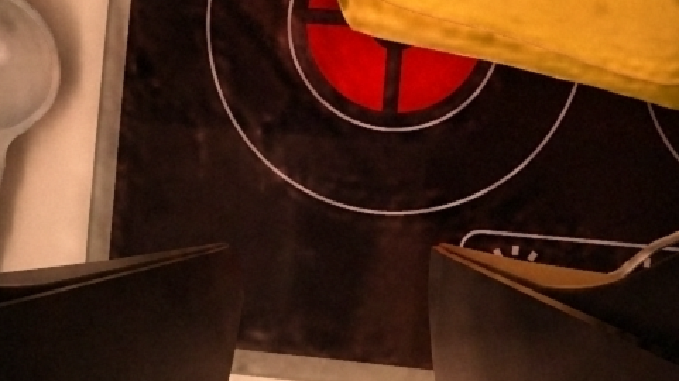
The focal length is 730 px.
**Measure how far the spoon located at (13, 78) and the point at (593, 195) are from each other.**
16.9 centimetres

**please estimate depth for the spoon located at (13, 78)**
21.5 centimetres

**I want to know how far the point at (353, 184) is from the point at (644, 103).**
8.4 centimetres

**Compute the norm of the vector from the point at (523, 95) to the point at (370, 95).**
4.3 centimetres

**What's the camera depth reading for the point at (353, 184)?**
20.5 centimetres

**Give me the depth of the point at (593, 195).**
20.0 centimetres

